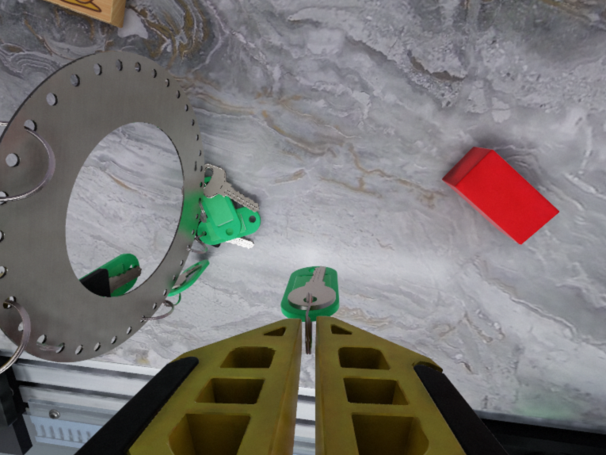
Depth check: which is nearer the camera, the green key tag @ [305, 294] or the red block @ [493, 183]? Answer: the green key tag
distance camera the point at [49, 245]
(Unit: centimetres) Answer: about 11 cm
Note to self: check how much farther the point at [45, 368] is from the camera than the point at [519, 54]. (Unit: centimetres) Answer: about 15 cm
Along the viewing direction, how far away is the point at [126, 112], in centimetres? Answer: about 13 cm
